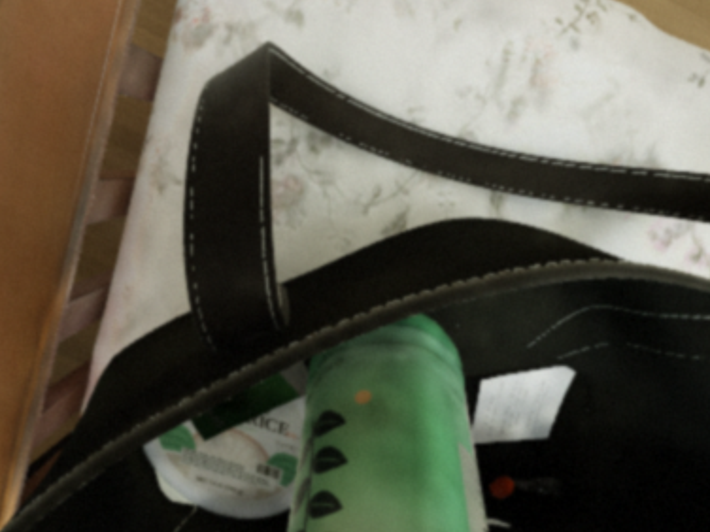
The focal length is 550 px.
Tell me how wide the till slip is.
Answer: ~7.1cm
